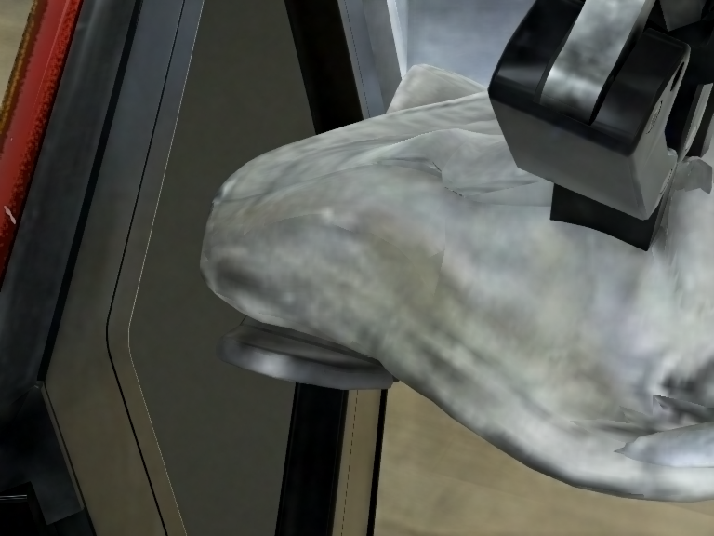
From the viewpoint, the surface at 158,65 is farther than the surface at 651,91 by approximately seventeen centimetres.
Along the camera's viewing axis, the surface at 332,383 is fifty-four centimetres out.
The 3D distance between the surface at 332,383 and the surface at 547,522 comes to thirty centimetres.
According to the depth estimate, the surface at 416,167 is fifty-four centimetres from the camera.
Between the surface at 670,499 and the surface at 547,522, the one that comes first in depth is the surface at 670,499.
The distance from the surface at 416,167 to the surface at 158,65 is eight centimetres.
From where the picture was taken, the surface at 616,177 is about forty-four centimetres away.
